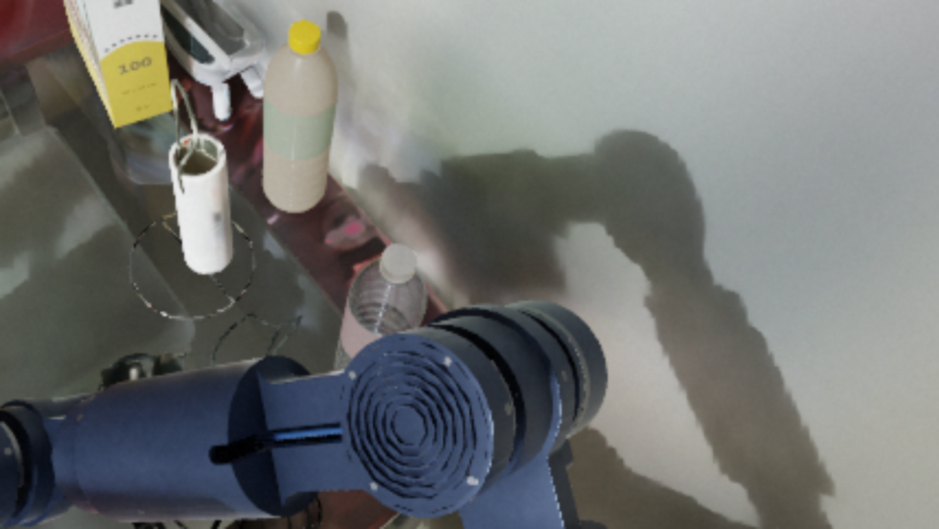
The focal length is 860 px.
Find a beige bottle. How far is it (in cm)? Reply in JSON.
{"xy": [290, 139], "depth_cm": 88.1}
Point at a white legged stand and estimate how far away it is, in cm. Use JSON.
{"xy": [183, 18], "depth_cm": 100.7}
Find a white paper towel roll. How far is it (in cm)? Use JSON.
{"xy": [196, 224], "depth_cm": 85.6}
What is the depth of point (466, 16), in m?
0.69
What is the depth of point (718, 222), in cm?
59.4
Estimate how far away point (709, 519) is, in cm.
79.7
